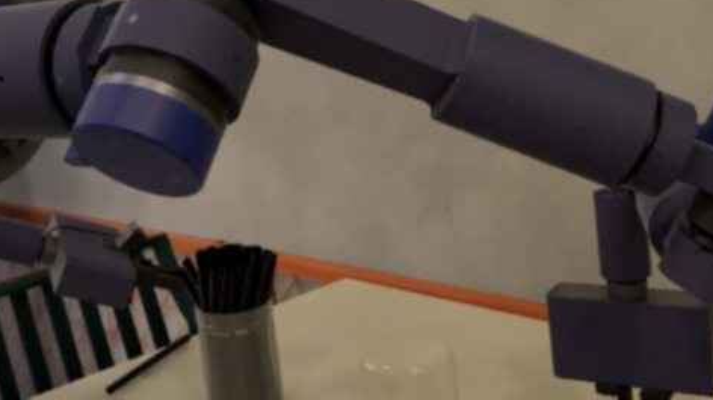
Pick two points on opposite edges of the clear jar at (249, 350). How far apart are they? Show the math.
Physical span ≈ 9.3 cm
Opposite edges: (200, 357), (277, 347)
Apparent span = √((277 - 200)² + (357 - 347)²) = 78 px
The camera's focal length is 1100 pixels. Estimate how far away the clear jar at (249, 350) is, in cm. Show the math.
Distance = focal length × physical span / apparent span = 1100 × 9.3 / 78 = 131.2 cm
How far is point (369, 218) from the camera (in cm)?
182.7
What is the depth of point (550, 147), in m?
0.677
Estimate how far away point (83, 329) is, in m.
2.689
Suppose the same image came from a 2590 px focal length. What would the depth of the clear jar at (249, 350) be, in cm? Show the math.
Distance = focal length × physical span / apparent span = 2590 × 9.3 / 78 = 308.8 cm
